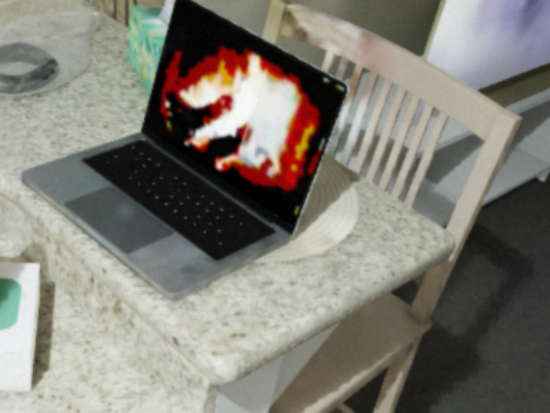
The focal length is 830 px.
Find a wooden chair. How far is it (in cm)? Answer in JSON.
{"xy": [345, 362], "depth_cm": 139.6}
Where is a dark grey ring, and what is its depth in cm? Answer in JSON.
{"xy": [53, 49], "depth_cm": 139.5}
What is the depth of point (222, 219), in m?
1.118
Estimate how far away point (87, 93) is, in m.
1.360
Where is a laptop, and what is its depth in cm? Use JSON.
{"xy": [272, 116], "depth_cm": 109.6}
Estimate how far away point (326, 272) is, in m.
1.088
